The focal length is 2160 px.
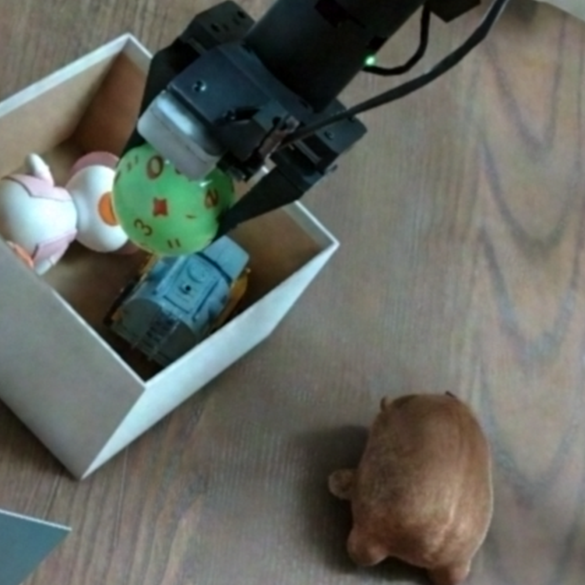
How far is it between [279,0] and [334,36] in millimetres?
38

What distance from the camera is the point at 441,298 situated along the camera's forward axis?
1429 mm

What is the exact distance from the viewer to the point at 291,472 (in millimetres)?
1291

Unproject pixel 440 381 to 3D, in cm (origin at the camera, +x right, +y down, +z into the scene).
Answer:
(9.5, 5.7, 138.5)

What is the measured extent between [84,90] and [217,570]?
30.6 centimetres

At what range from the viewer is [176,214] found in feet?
3.617

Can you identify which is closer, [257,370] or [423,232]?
[257,370]

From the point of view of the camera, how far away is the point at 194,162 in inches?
40.48

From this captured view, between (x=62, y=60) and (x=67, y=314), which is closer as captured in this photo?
(x=67, y=314)

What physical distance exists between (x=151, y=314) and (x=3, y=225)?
4.06 inches

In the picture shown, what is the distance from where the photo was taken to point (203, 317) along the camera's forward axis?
4.080 feet

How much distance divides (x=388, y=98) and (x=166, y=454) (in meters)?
0.363

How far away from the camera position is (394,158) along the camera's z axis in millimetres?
1487

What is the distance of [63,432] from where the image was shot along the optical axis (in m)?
1.209

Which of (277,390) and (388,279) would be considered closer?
(277,390)

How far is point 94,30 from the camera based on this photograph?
1.434 metres

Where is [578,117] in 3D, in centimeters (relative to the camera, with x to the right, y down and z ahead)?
(21.2, -12.9, 159.7)
